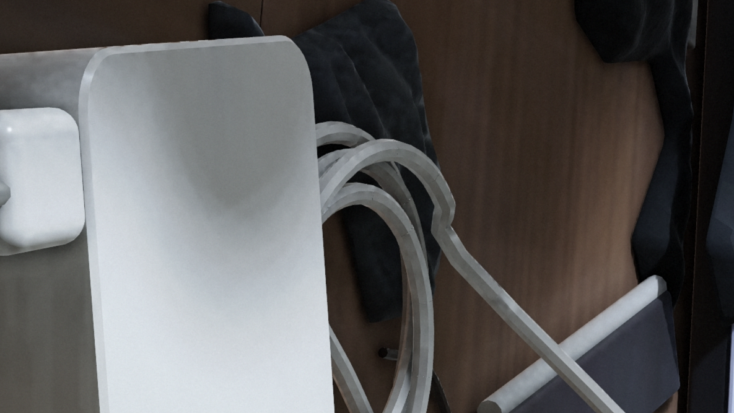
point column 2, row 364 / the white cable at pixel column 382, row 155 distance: 121 millimeters
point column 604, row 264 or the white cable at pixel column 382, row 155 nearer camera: the white cable at pixel column 382, row 155
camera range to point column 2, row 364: 407 millimeters
